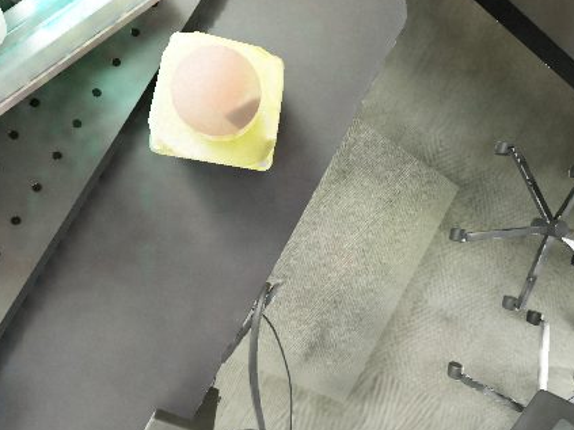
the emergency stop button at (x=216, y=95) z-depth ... 6.1 inches
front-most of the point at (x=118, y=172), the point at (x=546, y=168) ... The point at (x=118, y=172)
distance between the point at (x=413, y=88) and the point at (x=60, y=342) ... 44.8 inches
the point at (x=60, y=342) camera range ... 10.3 inches
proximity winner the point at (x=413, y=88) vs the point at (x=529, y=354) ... The point at (x=413, y=88)
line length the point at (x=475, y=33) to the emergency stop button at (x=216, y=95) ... 51.8 inches
